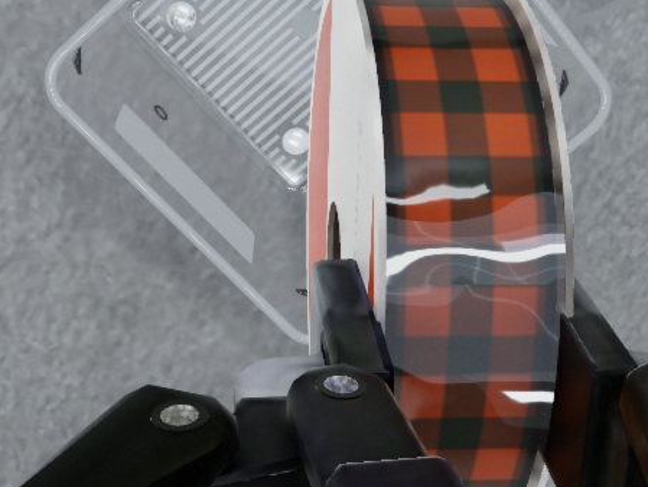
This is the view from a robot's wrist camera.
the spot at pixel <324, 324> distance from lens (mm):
151
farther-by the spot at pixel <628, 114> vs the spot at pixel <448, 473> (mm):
255
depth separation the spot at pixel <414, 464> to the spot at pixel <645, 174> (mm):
263
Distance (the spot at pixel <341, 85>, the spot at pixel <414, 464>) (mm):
92
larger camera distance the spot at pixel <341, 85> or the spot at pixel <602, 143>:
spot at pixel <602, 143>
